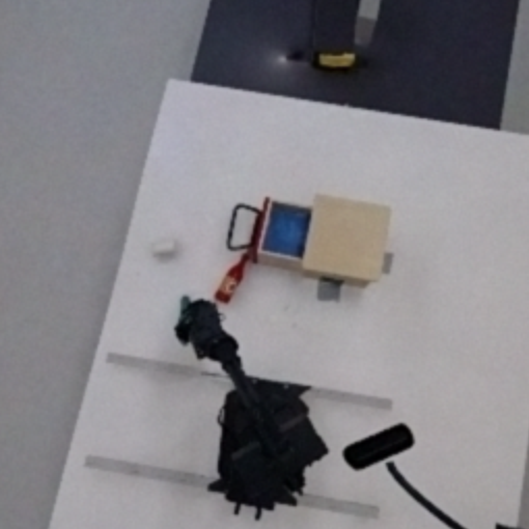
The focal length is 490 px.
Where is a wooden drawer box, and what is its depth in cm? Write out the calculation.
Position in the image: (347, 235)
Endpoints: (340, 279), (353, 199)
Size in the image = sqrt((353 - 340)**2 + (279 - 199)**2) = 81 px
Actual size ~ 16.0 cm
Depth = focal length * actual size / size in the image = 490 * 16.0 / 81 = 96.8 cm
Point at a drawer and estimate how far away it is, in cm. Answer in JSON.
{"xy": [258, 249], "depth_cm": 95.1}
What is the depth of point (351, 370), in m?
0.999
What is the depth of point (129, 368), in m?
1.012
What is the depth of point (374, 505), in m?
0.959
